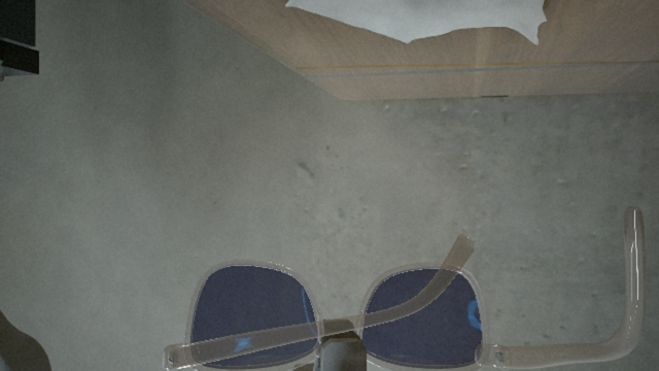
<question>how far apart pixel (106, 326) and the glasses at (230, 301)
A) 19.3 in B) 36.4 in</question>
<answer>B</answer>
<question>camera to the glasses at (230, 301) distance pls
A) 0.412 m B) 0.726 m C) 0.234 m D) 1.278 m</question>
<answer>C</answer>
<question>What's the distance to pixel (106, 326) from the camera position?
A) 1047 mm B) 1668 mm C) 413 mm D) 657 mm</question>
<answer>A</answer>
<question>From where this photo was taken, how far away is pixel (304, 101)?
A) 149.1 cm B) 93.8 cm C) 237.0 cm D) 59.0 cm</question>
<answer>B</answer>
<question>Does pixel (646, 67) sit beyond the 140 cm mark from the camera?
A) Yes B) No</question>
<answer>B</answer>
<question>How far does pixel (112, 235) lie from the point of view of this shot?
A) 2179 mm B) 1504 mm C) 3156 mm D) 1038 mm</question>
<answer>D</answer>
